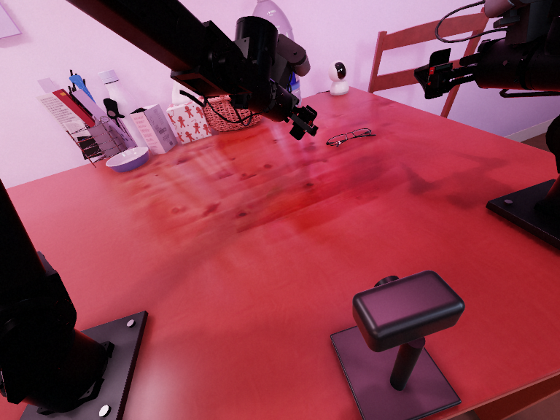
camera to the round dish located at (124, 160) distance pls
Use centimeters. Return JSON. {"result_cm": 82.4}
The glasses located at (340, 138) and the wire rack located at (106, 144): which one is nearer to the camera? Return JSON. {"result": "glasses"}
depth from camera for the white carton located at (160, 127)
Use centimeters. Return JSON. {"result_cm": 79.7}
From where the camera stands, is the spot at pixel (305, 359) or the gingerbread man tissue box located at (189, 120) closer? Return JSON. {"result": "spot at pixel (305, 359)"}
How long would a straight line from the long blue packet located at (73, 78) to the wire rack located at (106, 144) be? Use centimeters. Return JSON. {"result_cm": 21.4}
